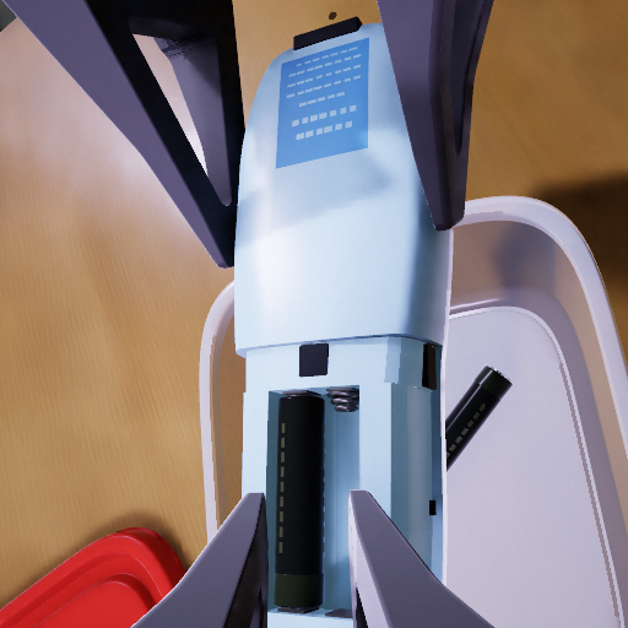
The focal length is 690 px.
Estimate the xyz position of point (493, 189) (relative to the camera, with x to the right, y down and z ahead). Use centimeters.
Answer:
(6.1, -4.2, 23.3)

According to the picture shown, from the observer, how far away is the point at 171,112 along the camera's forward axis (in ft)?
0.513

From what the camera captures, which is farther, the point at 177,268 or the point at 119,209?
the point at 119,209

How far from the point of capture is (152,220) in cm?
30.0

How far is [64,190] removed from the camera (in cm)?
33.0

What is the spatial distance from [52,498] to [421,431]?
0.204 m

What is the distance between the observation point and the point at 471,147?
0.240 meters

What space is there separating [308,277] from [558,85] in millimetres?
134

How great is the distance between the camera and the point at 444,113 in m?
0.133

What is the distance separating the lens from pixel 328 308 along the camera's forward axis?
147 mm

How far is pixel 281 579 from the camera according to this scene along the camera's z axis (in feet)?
0.454

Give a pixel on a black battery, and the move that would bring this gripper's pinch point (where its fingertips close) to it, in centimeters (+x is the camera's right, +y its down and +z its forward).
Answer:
[293, 486], offset (-0.3, 0.1, 2.7)

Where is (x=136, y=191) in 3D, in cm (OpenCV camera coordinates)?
(-7.9, -5.4, 30.8)

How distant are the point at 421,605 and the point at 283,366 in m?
0.082

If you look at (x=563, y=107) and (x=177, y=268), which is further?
(x=177, y=268)

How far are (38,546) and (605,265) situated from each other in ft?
0.801

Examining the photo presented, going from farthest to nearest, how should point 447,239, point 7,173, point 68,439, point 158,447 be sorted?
point 7,173, point 68,439, point 158,447, point 447,239

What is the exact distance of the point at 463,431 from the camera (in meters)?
0.207
